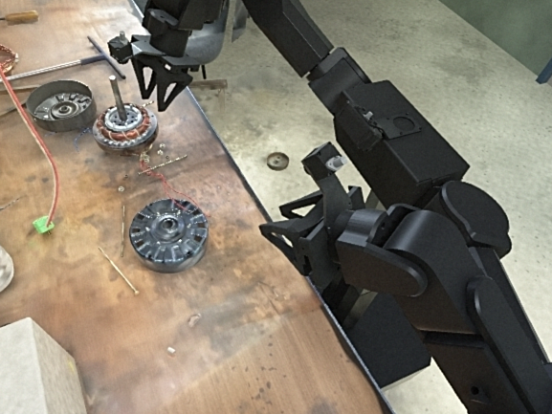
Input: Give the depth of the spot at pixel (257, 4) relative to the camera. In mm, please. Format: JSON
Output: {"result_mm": 841}
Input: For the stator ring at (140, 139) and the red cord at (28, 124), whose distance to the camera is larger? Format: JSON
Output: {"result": "stator ring"}
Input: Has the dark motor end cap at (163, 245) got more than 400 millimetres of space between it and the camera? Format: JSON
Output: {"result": true}
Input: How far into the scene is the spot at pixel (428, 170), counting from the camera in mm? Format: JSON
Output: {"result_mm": 673}
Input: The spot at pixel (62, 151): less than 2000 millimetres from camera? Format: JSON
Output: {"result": true}
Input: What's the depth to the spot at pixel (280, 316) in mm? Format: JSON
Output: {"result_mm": 670}
